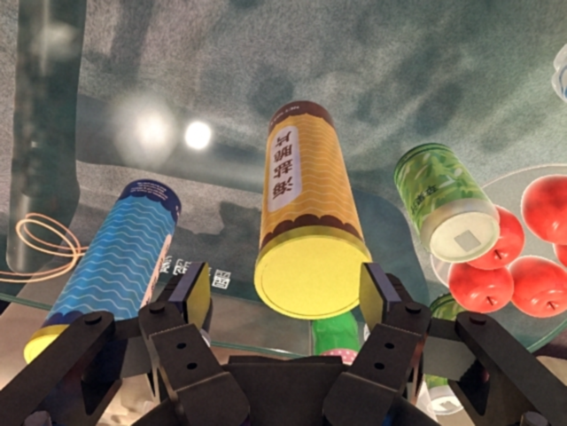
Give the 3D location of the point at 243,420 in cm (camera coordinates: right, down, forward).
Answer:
(-0.8, 3.9, 7.1)

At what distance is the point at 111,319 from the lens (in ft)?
0.388

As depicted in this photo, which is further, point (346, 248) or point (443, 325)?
point (346, 248)

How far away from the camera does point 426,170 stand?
1.137 feet

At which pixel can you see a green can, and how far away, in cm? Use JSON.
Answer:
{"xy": [449, 198], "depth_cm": 30.8}

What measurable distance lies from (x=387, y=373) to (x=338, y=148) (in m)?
0.243

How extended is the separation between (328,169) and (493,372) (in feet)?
0.586

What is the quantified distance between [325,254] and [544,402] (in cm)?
12.9

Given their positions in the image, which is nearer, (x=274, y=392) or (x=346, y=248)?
(x=274, y=392)

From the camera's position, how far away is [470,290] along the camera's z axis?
1.394 feet

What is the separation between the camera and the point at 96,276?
29.7cm

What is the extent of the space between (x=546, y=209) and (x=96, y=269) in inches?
16.28

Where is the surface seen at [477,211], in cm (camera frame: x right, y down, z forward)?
(15.4, -0.1, 29.7)

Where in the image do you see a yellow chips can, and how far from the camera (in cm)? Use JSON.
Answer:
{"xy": [293, 259], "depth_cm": 21.0}

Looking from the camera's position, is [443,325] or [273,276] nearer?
[443,325]

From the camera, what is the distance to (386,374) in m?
0.087

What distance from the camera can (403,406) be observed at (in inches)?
3.37

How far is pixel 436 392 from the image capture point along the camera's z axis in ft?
1.573

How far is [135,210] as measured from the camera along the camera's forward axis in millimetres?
366
